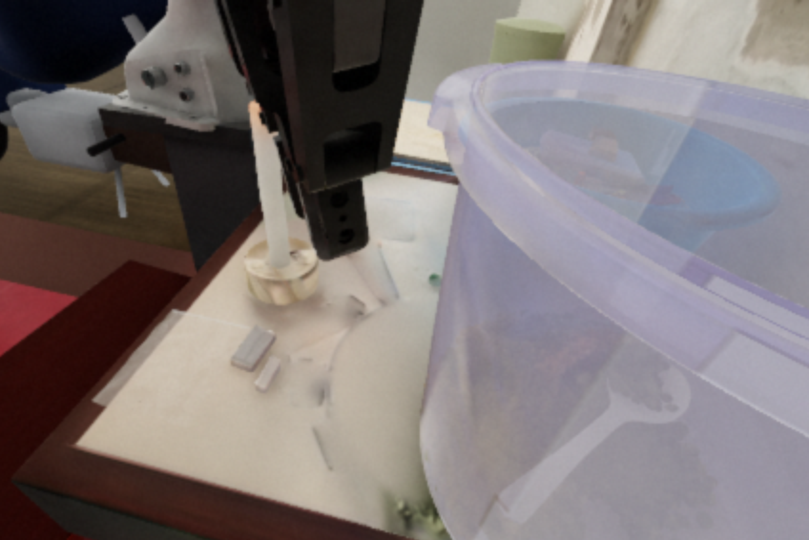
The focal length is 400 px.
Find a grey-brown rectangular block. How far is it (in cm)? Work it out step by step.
Position in the image: (250, 359)
Edge pixels: (239, 368), (267, 330)
Size in pixels = sqrt((267 - 239)^2 + (368 - 330)^2) = 47 px
Physical size: about 3.1 cm
Depth = focal length * physical size / size in pixels = 400 * 3.1 / 47 = 26.4 cm
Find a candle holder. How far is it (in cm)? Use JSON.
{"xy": [269, 273], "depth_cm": 28.7}
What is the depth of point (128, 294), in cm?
57.9
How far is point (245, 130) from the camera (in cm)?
49.7
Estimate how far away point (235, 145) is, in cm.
52.8
